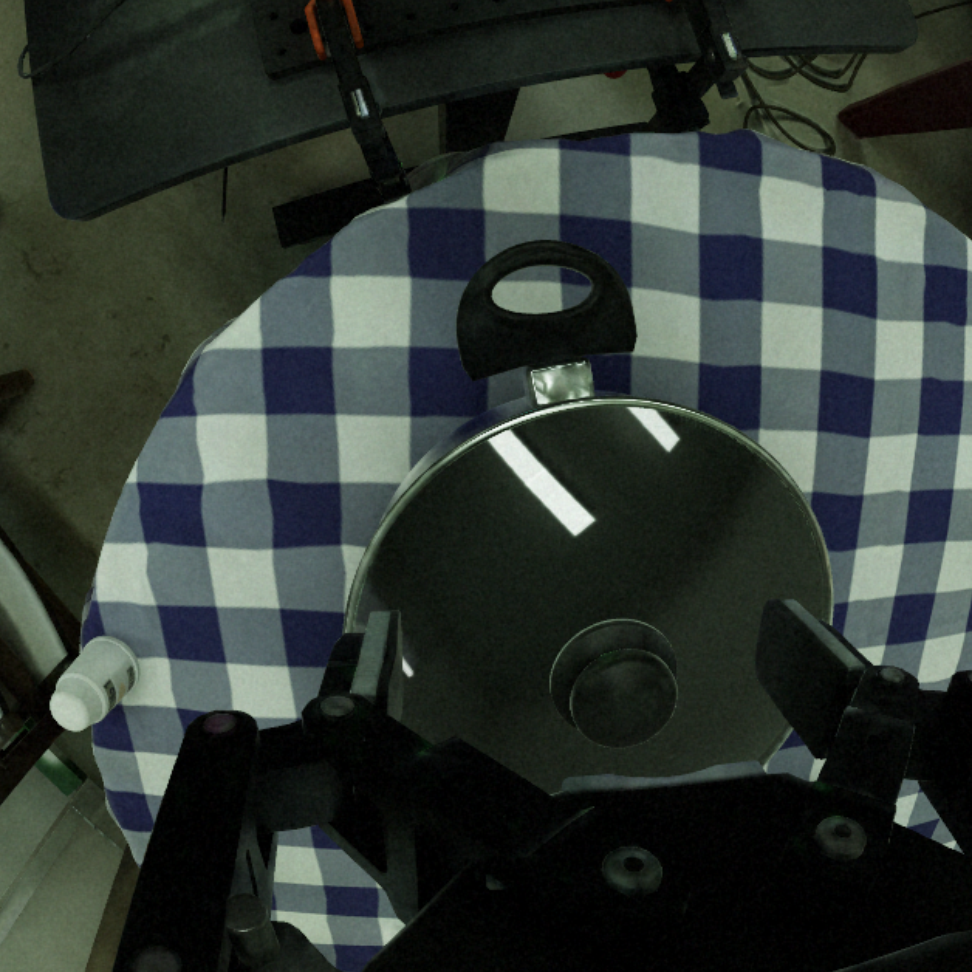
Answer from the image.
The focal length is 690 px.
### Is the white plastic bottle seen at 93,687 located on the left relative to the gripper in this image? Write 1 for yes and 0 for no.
1

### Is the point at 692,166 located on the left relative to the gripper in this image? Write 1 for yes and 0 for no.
0

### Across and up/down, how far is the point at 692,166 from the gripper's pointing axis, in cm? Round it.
right by 11 centimetres, up by 16 centimetres

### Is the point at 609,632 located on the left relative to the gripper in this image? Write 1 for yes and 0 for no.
0

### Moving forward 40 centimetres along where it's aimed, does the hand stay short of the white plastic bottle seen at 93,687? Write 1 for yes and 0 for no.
0

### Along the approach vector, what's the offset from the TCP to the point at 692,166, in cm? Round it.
26 centimetres

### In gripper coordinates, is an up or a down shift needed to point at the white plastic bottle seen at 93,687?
down

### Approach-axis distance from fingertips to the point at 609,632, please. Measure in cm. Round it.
11 centimetres

